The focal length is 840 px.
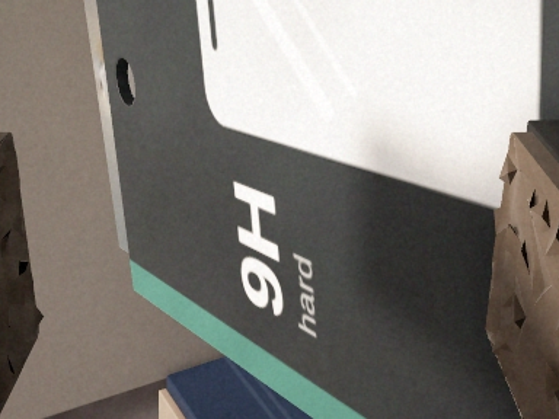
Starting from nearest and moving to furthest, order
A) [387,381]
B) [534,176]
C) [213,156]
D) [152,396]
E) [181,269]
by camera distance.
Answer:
[534,176], [387,381], [213,156], [181,269], [152,396]

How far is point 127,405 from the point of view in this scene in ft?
4.948

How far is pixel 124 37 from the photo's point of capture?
17.6 centimetres

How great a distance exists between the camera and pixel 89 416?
4.846ft

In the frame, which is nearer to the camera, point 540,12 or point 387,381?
point 540,12

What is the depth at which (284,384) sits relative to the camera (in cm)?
15.1

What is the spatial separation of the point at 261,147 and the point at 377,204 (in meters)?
0.030

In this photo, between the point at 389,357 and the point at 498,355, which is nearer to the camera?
the point at 498,355

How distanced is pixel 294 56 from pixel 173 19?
1.54 inches

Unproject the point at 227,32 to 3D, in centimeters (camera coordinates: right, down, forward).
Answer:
(-0.9, -3.0, 14.0)

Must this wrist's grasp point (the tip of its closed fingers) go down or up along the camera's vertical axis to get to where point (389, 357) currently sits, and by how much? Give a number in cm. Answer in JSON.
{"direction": "down", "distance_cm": 1.9}

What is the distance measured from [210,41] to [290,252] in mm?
40

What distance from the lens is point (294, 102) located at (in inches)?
5.04

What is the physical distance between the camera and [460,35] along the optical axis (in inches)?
3.80

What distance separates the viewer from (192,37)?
0.151m

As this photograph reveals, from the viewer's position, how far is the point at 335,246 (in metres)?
0.127

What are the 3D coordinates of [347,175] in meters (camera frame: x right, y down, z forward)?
(0.010, -0.005, 0.121)

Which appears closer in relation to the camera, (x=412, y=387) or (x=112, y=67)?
(x=412, y=387)

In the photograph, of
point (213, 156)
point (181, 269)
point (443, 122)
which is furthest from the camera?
point (181, 269)

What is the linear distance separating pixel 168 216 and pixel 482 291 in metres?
0.089

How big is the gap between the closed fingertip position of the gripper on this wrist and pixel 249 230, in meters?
0.058

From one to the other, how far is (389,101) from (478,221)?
0.020m

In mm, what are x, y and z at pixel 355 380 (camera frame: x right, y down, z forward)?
(12, 27, 131)

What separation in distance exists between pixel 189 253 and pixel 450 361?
7.5cm

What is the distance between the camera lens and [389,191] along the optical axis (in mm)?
114

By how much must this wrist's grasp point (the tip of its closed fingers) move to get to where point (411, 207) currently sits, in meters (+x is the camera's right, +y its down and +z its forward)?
(0.019, -0.003, 0.019)

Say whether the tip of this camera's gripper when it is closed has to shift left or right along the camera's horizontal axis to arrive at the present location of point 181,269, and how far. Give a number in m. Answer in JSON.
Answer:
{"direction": "left", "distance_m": 0.019}
